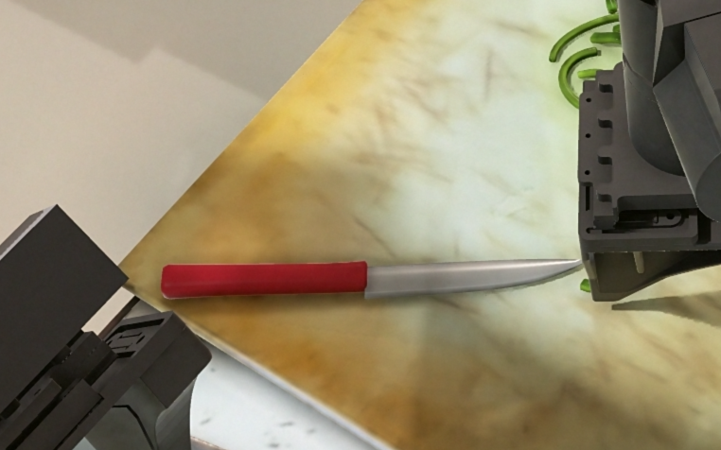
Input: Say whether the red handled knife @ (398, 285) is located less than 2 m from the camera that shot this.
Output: Yes.
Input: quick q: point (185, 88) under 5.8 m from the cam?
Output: Yes.
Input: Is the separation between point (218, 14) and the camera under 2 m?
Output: No.
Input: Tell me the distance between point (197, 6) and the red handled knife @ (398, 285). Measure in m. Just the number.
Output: 1.6
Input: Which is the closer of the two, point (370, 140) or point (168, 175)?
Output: point (370, 140)
